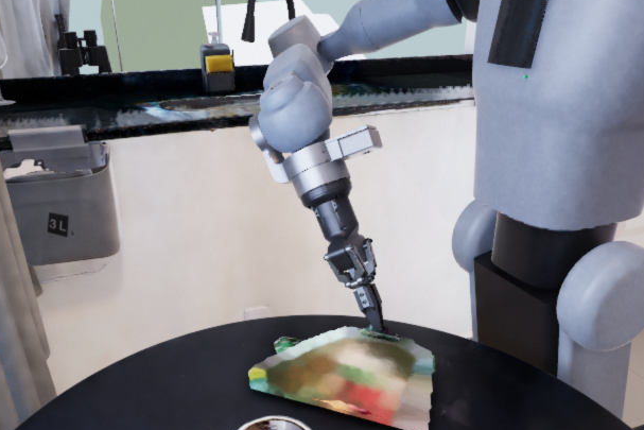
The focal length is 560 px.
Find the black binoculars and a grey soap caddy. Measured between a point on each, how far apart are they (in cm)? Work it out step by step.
Black binoculars: at (67, 59), depth ≈ 175.4 cm
Grey soap caddy: at (219, 81), depth ≈ 175.8 cm
Gap in the image plane ≈ 48.3 cm
Depth gap = 175.8 − 175.4 = 0.4 cm
Straight-line distance = √(gap in the image plane² + depth gap²) = √(48.3² + 0.4²) = 48.3 cm
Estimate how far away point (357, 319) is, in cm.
80.8
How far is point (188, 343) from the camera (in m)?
0.76
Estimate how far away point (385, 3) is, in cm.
87.0
